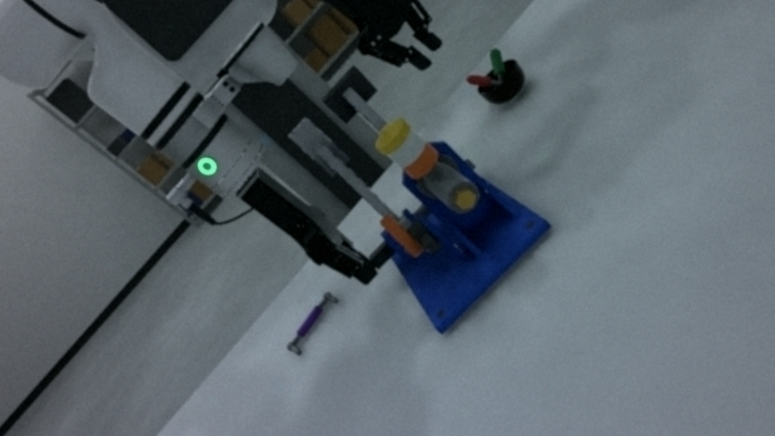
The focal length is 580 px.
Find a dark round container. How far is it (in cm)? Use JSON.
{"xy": [516, 73], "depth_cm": 59.8}
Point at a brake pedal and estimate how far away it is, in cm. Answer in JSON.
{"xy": [344, 94], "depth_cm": 50.9}
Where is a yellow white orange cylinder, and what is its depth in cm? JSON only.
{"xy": [406, 139], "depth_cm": 41.4}
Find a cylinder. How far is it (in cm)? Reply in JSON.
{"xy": [442, 181], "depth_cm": 42.4}
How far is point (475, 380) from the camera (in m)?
0.39
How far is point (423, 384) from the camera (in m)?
0.42
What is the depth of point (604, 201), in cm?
40.8
